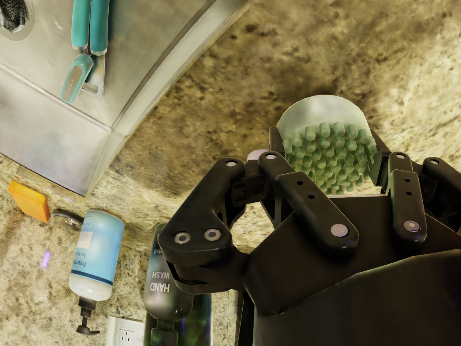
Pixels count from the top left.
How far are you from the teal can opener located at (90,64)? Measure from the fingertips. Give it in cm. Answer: 29.6 centimeters
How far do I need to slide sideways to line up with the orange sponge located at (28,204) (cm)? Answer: left by 40.6 centimeters
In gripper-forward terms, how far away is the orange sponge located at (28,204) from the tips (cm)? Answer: 5.4 centimeters
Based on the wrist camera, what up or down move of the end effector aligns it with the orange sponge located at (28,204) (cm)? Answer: down by 14.0 centimeters
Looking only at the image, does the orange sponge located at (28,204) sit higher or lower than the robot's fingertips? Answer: lower
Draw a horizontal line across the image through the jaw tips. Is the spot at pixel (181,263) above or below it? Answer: below
